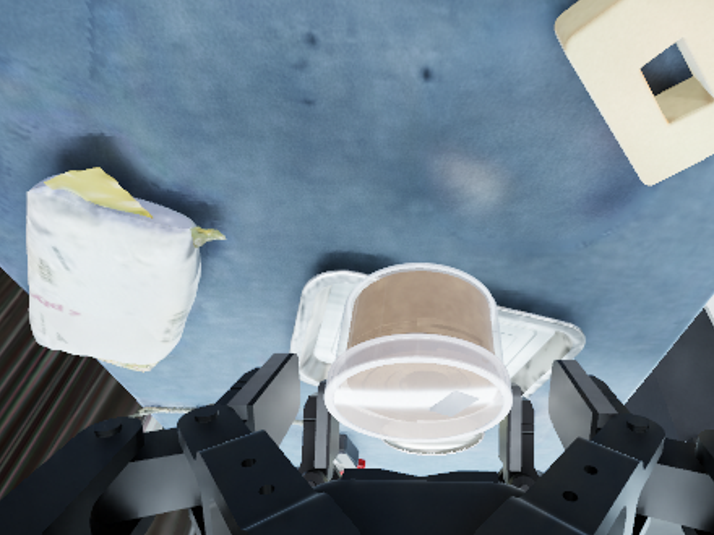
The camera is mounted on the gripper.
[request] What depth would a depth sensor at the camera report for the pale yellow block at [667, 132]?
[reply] about 0.201 meters
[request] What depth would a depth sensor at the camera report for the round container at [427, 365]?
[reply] about 0.161 meters
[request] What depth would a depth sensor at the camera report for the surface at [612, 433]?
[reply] about 0.088 meters
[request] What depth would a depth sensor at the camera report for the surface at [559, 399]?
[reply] about 0.126 meters
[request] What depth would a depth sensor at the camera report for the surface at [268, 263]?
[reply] about 0.363 meters
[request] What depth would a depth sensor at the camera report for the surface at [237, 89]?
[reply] about 0.261 meters
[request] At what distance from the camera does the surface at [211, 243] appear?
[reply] about 0.355 meters
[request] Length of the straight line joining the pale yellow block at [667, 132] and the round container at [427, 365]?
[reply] about 0.176 meters
